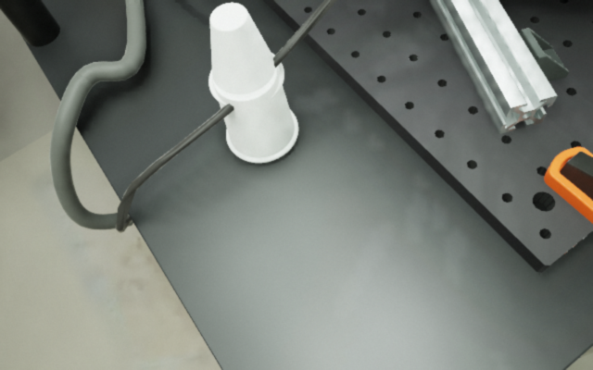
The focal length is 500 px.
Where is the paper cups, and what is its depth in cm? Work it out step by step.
Position in the image: (253, 112)
Opposite edges: (226, 124), (289, 110)
Size in pixels = √((289 − 226)² + (124 − 110)²) = 65 px
Physical size ≈ 3.7 cm
Distance = focal length × physical size / size in pixels = 500 × 3.7 / 65 = 28.5 cm
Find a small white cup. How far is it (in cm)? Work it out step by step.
Position in the image: (239, 40)
Opposite edges: (241, 94), (242, 5)
Size in pixels = √((242 − 241)² + (94 − 5)²) = 89 px
Physical size ≈ 4.3 cm
Distance = focal length × physical size / size in pixels = 500 × 4.3 / 89 = 24.2 cm
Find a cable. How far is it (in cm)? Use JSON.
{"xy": [133, 47], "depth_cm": 32.8}
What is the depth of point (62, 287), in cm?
114.6
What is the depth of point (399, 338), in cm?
24.8
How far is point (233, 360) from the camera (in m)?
0.251
